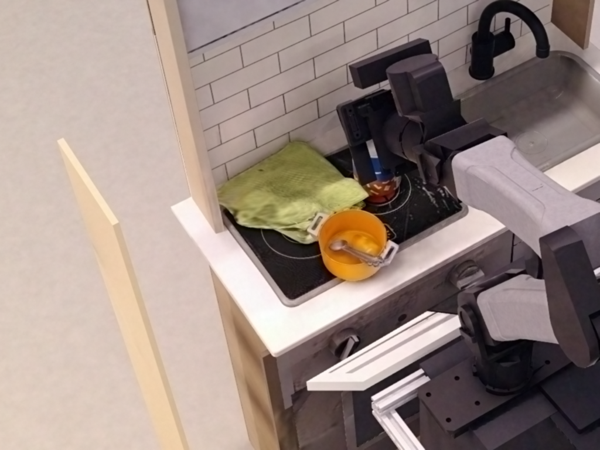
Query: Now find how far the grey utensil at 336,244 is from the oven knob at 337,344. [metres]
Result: The vector from the oven knob at 337,344 to the grey utensil at 336,244 has a length of 0.13 meters.
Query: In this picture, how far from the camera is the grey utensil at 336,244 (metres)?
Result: Judging by eye, the grey utensil at 336,244 is 1.55 meters from the camera.
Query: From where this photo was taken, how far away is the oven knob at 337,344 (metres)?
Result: The oven knob at 337,344 sits 1.52 meters from the camera.
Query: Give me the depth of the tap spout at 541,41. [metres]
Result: The scene depth at the tap spout at 541,41 is 1.61 meters.
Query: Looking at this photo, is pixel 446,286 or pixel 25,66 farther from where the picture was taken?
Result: Of the two, pixel 446,286 and pixel 25,66, the farther is pixel 25,66.
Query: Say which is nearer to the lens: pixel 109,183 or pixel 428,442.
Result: Looking at pixel 109,183 and pixel 428,442, the camera sits closer to pixel 428,442.
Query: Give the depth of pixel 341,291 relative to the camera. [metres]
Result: The range from the camera to pixel 341,291 is 1.51 meters.
